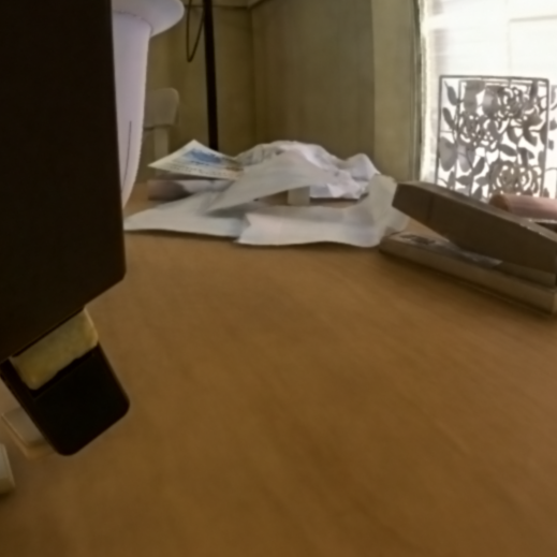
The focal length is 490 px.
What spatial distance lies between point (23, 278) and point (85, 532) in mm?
83

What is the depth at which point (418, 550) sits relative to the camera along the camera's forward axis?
106mm

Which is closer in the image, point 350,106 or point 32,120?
point 32,120

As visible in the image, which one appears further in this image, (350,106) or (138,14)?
(350,106)

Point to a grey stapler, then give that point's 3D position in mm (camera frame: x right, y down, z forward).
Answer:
[531,274], at (152, -4, 265)

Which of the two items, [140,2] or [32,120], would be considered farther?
[140,2]

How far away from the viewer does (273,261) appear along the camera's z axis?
328mm

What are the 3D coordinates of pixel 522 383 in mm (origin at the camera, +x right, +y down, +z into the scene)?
(104, 41, 186)

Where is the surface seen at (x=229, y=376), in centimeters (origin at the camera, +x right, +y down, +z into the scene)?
(-1.8, 3.7, 18.3)

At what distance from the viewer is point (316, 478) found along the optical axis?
0.13 metres

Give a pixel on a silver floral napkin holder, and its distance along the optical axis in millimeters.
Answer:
(446, 150), 557 millimeters

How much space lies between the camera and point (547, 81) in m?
0.42

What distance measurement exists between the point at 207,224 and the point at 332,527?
12.75 inches

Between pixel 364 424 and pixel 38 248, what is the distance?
5.20 inches

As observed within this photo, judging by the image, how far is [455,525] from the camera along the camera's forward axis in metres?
0.11

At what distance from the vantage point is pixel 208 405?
163 millimetres

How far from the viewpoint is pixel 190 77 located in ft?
4.63

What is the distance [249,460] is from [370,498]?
3.8 centimetres

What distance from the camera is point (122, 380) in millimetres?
174
